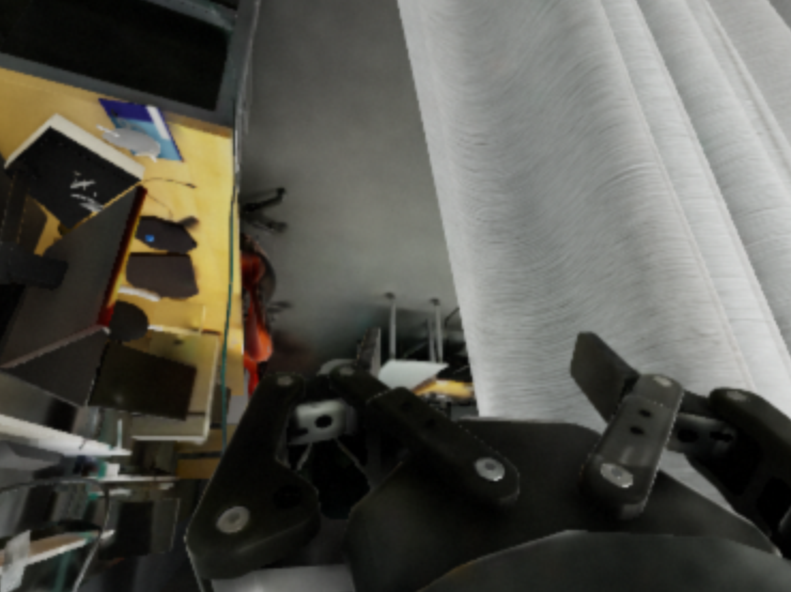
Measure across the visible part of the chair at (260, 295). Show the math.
Real span: about 65.5 cm
Opposite edges: (256, 241), (265, 358)
Apparent span = sqrt((265 - 256)^2 + (358 - 241)^2) = 117 px
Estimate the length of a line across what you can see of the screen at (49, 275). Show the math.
Real span: about 57.7 cm
Opposite edges: (25, 360), (83, 156)
Apparent span = sqrt((83 - 25)^2 + (360 - 156)^2) = 212 px
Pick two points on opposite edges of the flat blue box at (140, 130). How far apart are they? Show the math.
Real span: about 13.4 cm
Opposite edges: (136, 155), (145, 105)
Apparent span = sqrt((145 - 136)^2 + (155 - 105)^2) = 51 px
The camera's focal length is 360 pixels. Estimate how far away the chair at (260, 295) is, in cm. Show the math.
Depth = focal length * real span / apparent span = 360 * 65.5 / 117 = 201.5 cm
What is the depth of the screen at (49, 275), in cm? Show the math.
Depth = focal length * real span / apparent span = 360 * 57.7 / 212 = 98.0 cm
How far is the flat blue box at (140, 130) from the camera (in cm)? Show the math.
Depth = focal length * real span / apparent span = 360 * 13.4 / 51 = 94.6 cm
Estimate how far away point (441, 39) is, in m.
0.39
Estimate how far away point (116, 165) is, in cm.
104.7
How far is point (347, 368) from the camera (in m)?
0.12
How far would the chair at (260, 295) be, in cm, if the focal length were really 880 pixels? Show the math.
Depth = focal length * real span / apparent span = 880 * 65.5 / 117 = 492.6 cm
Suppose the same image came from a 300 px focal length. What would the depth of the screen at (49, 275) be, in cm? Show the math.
Depth = focal length * real span / apparent span = 300 * 57.7 / 212 = 81.7 cm
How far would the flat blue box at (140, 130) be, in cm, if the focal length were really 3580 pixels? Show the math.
Depth = focal length * real span / apparent span = 3580 * 13.4 / 51 = 940.6 cm
